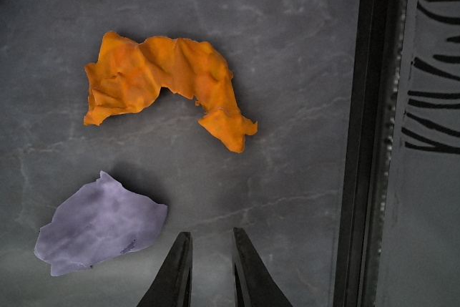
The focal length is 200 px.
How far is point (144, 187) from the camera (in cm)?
12.3
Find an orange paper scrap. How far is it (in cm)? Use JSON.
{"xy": [135, 74], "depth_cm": 10.4}
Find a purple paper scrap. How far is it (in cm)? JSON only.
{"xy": [105, 236], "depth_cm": 10.7}
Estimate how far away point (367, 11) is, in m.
0.150
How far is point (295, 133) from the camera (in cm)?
12.1
